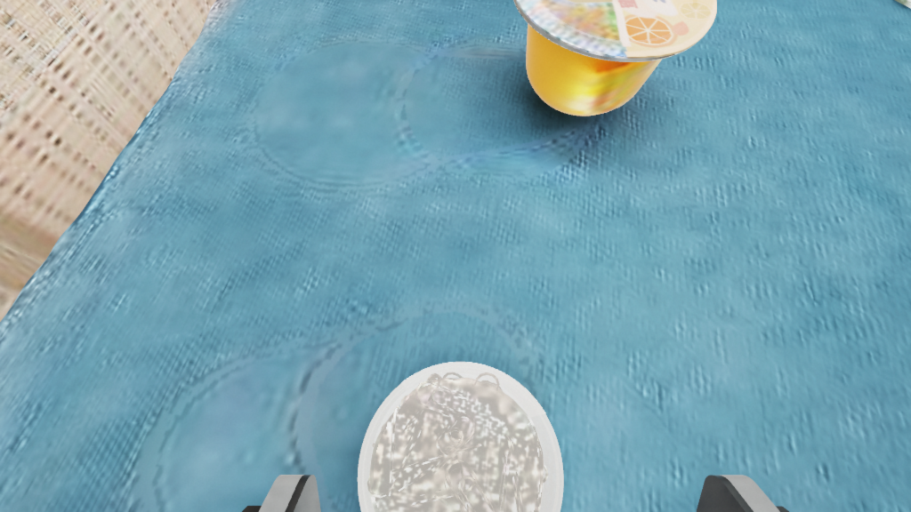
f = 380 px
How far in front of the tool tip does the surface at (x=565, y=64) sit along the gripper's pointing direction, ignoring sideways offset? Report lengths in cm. 12.5
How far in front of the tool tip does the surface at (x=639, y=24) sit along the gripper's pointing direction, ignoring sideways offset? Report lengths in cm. 11.6
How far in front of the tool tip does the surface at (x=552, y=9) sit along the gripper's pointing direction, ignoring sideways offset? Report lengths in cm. 12.1
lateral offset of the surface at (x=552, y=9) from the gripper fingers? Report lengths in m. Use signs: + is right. 0.030
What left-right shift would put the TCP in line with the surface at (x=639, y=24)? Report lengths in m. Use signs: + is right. 0.066
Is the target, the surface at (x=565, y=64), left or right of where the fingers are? right
